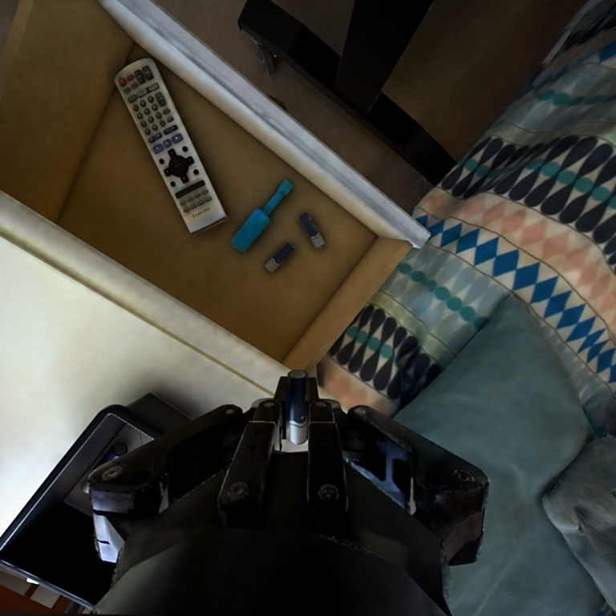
With the gripper as reference, the silver remote control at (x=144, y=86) sits to the left.
Lining the jaws up with the large battery at (x=305, y=218) requires a translation of 4 millimeters right and 149 millimeters up.
As far as I can tell, the silver remote control is 300 millimeters from the camera.
